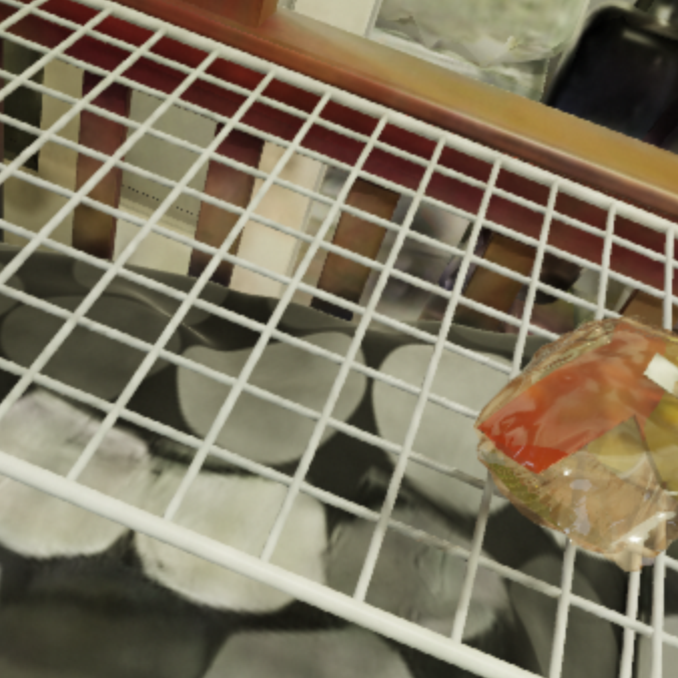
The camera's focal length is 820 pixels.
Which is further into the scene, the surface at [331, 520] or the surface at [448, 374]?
the surface at [448, 374]
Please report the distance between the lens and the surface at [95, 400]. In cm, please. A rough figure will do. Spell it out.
twenty-two centimetres
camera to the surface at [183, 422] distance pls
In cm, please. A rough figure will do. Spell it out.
forty-one centimetres
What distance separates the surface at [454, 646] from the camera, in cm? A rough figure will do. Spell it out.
twenty centimetres
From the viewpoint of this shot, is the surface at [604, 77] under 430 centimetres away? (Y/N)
Y
